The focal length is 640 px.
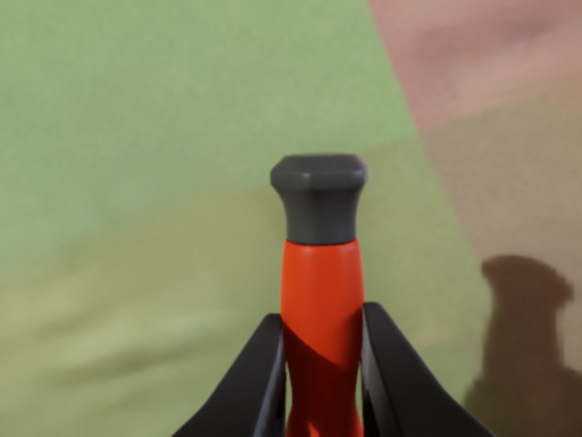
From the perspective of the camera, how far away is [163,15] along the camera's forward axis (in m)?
0.16

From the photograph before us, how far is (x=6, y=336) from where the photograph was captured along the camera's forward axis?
0.17 meters

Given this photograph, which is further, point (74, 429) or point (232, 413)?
point (74, 429)

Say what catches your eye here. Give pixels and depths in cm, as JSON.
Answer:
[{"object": "orange screwdriver", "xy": [327, 397], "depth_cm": 10.8}]

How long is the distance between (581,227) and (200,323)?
103 millimetres

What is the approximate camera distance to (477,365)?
171mm

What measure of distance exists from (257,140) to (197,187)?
0.066 feet

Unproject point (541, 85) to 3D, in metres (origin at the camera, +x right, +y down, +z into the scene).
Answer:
(0.063, -0.033, 0.159)

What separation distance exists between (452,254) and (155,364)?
8.6 centimetres

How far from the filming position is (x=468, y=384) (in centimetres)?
17.1

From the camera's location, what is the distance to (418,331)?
17.0 centimetres

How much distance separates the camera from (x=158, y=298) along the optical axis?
0.17 meters

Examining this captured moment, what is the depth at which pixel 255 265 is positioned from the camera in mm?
169

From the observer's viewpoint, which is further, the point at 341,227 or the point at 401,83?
the point at 401,83

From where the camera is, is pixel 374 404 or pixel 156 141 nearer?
pixel 374 404

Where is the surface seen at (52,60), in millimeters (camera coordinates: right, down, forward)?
(-61, -41, 164)

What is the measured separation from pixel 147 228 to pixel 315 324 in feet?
0.26

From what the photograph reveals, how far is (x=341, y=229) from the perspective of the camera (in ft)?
0.34
